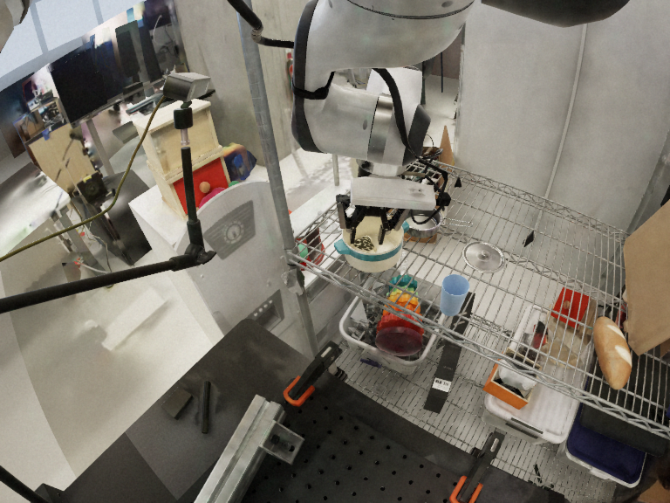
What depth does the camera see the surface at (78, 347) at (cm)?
141.8 centimeters

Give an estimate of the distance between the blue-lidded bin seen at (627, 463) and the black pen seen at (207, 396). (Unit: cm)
110.5 centimeters

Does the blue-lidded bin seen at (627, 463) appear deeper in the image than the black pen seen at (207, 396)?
Yes

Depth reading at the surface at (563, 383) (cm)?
45.5 centimeters

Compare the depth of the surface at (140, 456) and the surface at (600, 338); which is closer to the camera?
The surface at (140, 456)

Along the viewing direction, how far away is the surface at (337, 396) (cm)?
46.5 centimeters

